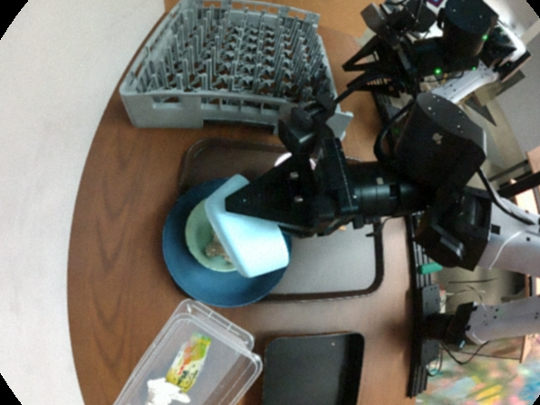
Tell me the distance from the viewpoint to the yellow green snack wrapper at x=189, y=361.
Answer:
Approximately 28.9 cm
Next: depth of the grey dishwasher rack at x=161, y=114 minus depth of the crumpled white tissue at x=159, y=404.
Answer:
Approximately 16.1 cm
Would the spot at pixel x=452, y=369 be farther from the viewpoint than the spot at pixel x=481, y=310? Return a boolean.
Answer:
True
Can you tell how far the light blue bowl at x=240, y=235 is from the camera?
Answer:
Approximately 19.6 cm
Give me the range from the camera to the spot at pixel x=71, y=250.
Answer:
Approximately 30.7 cm
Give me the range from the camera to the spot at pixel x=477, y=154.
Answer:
Approximately 10.8 cm
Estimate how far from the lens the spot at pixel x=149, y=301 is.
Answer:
Approximately 31.9 cm
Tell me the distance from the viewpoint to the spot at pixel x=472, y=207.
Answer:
Approximately 15.4 cm
